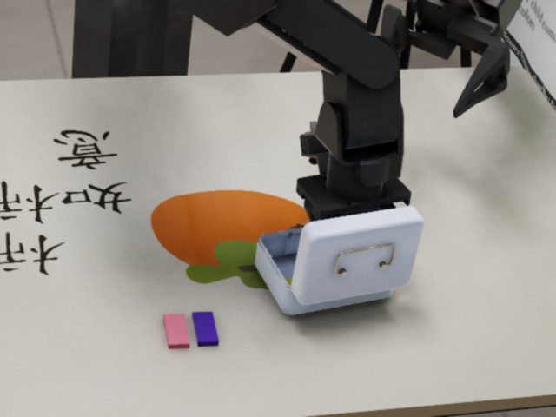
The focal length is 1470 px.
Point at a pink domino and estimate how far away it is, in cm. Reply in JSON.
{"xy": [175, 341], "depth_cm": 143.5}
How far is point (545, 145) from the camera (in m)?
1.810
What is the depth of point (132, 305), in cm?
148.0
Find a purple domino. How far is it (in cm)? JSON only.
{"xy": [203, 326], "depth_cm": 145.8}
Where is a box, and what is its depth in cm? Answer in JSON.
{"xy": [322, 255], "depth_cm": 141.6}
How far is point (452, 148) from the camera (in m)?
1.780
